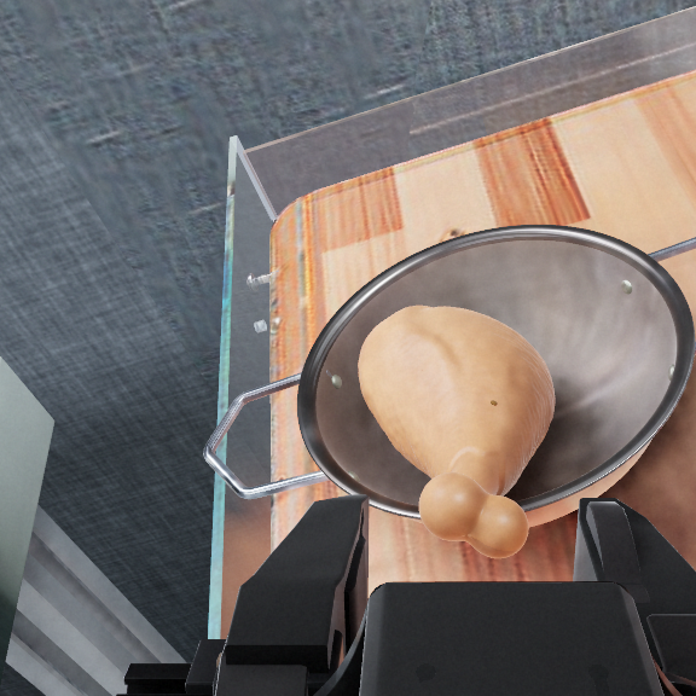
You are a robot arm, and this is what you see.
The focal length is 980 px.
### fingertips to the surface at (262, 52), full move in tool frame pls
In centimetres, please.
7.6cm to the left, 6.8cm up and 27.2cm forward in the hand's frame.

### Which way and how far, horizontally and vertically, to line the fingers up with the chicken drumstick at (471, 412) in centimetres?
0.2cm to the right and 0.7cm up, roughly.

### To line the tool tip up with the surface at (419, 311), do you move up or down in the image?
It's up.

### How far should the hand move laterally to line up with the surface at (115, 309) in centimetres?
Roughly 16.2cm to the left for the surface at (115, 309).

### Along the tool's pointing axis, how far past the tip is the chicken drumstick at (471, 412) in centimetres?
Around 4.6cm to go.

### How far must I translate sideways so my jaws align with the surface at (419, 311) in centimetres?
0.9cm to the left or so.

### Ignoring left-right and up-down, how far ahead of the fingers along the gripper's pointing direction is the surface at (419, 311) in centimetres?
Close to 8.4cm.

